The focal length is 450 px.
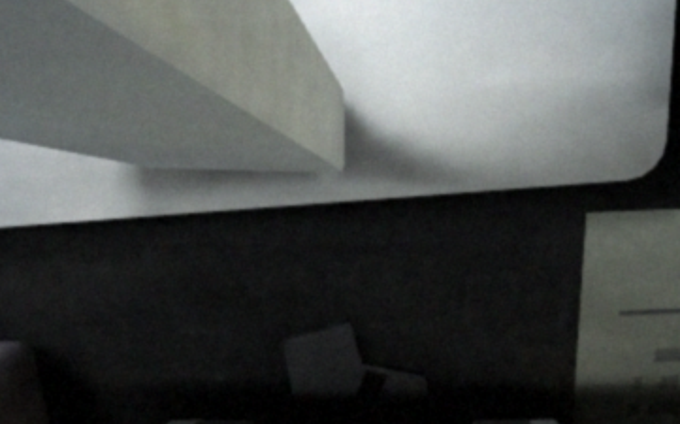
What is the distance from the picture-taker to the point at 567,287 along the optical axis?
0.275 ft

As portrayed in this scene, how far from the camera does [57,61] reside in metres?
0.025

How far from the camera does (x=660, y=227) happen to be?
0.080 m

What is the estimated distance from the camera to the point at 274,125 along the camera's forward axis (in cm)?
4.2

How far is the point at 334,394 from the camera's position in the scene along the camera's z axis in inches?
3.49

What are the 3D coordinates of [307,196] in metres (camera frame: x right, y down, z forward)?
(-0.005, -0.002, 0.078)

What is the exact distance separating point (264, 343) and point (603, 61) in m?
0.079

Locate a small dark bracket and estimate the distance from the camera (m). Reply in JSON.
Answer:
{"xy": [323, 374], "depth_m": 0.088}

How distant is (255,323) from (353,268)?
2.3cm

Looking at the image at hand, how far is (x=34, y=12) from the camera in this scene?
0.019m

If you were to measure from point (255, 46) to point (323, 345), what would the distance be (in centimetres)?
6.4

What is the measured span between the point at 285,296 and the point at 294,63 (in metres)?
0.053

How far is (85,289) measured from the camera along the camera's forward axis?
9.3 centimetres

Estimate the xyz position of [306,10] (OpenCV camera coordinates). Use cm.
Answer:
(-0.5, -3.0, 7.5)

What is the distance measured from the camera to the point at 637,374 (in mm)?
84
